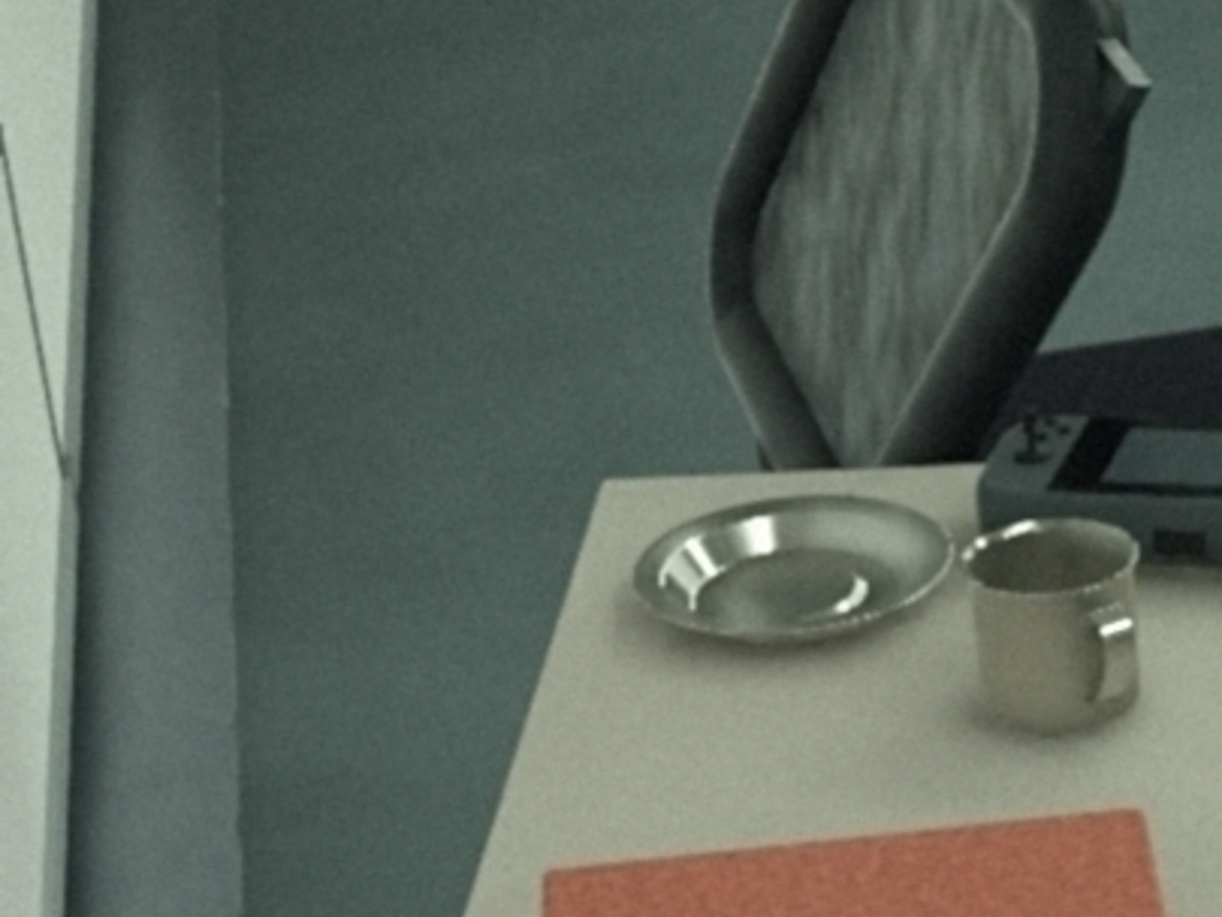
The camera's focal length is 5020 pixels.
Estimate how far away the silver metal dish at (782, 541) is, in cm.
212.0
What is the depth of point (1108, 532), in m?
2.024
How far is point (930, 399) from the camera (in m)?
2.430
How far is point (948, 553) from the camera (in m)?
2.127
